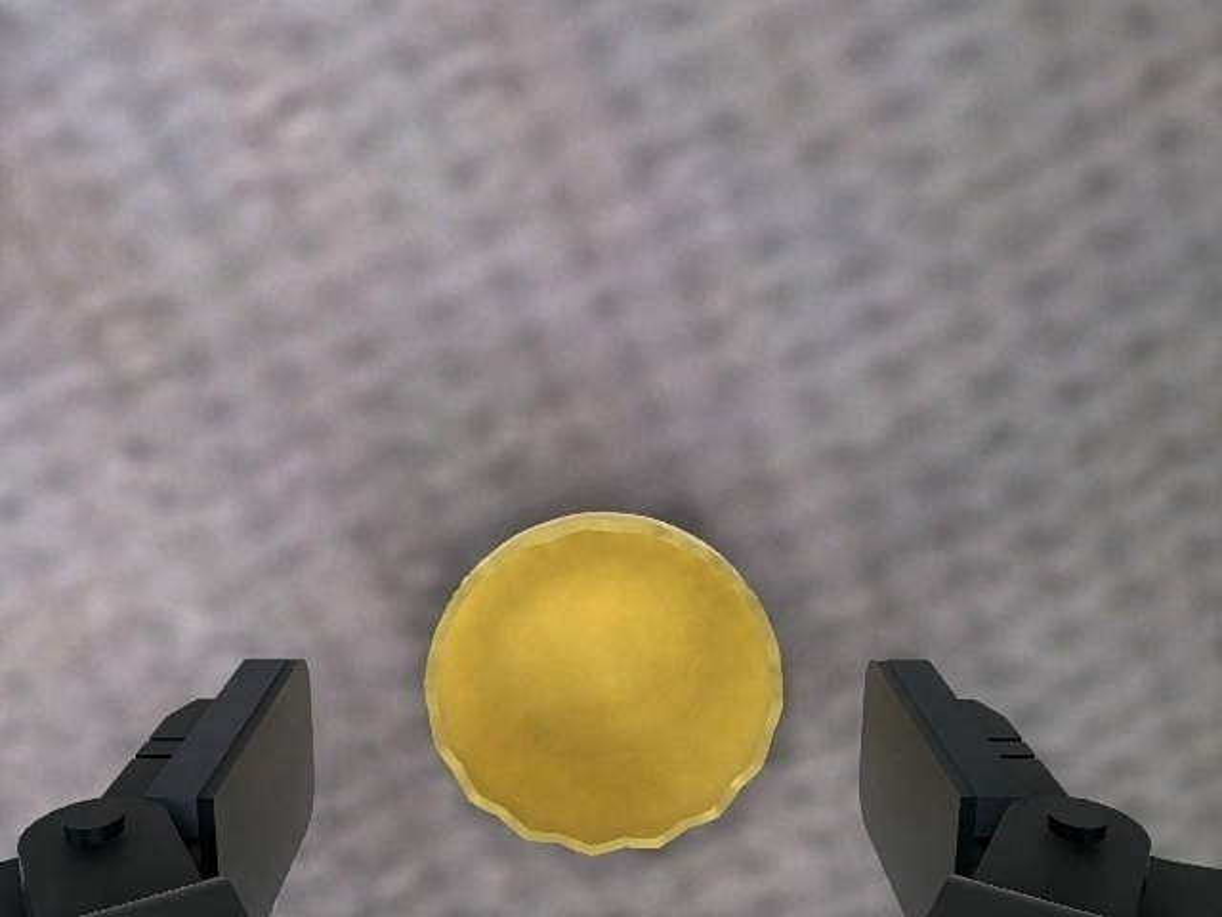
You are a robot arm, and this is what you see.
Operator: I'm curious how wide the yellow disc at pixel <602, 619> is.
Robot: 0.05 metres
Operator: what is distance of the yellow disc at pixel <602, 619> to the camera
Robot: 0.17 metres
